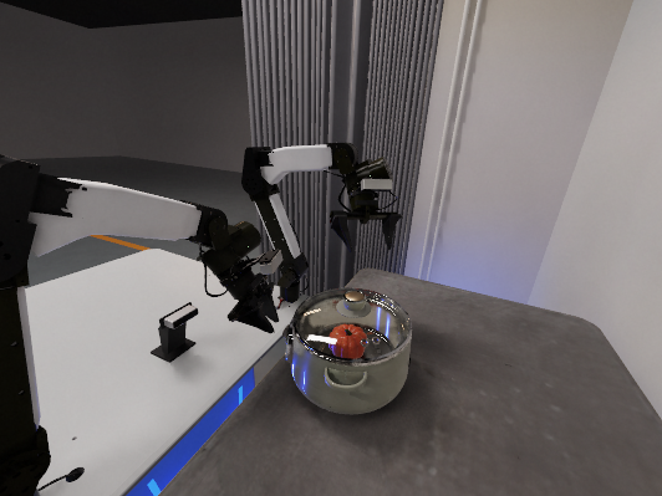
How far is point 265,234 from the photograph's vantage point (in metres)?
2.151

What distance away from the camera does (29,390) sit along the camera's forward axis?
1.128 ft

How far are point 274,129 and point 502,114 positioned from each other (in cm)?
131.9

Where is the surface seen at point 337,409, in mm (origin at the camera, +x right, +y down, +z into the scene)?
(16, 284, 492)

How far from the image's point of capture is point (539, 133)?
1.222 meters

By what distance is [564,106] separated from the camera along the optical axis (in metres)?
1.151

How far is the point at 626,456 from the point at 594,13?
60.24 inches

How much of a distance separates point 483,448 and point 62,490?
62.9 centimetres

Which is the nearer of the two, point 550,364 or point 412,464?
point 412,464

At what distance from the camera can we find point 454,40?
4.146 feet

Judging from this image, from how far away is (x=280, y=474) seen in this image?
0.433m

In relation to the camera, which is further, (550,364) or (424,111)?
(424,111)

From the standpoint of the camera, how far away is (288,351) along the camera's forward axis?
547 millimetres

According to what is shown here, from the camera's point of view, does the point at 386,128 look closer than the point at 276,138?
Yes

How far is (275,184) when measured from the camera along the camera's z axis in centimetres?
79.5

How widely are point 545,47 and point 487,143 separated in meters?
0.423

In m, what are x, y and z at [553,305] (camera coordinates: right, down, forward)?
(0.974, 0.248, 1.128)
